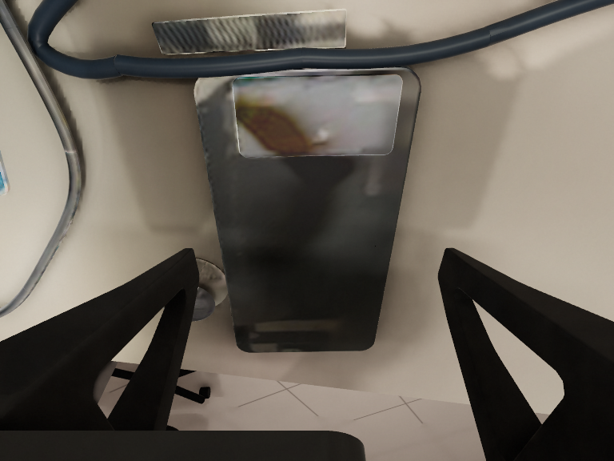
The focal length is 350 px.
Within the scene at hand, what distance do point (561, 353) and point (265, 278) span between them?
0.375 ft

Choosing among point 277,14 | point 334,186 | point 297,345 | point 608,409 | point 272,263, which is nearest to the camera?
point 608,409

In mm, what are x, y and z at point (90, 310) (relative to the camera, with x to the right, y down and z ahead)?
(-48, 18, 78)

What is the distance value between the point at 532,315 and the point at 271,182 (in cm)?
9.2

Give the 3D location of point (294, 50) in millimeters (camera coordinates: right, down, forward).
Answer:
(-4, -55, 107)

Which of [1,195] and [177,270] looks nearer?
[177,270]

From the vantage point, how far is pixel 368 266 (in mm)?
157

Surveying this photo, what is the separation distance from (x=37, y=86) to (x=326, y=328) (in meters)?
0.153

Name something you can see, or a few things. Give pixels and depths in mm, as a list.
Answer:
- thick dark cable [179,70]: 108 mm
- dark grey phone [287,221]: 143 mm
- office chair [205,395]: 1586 mm

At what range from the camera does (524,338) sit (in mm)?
82

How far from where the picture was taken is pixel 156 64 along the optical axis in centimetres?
10.7

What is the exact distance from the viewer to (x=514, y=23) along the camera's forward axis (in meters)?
0.105

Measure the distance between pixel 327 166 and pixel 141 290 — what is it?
0.246 feet

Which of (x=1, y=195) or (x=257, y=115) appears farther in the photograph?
(x=1, y=195)

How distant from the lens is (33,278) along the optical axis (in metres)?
0.163

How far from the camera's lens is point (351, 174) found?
0.433 feet

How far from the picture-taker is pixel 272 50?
0.112 metres

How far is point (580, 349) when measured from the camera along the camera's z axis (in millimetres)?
66
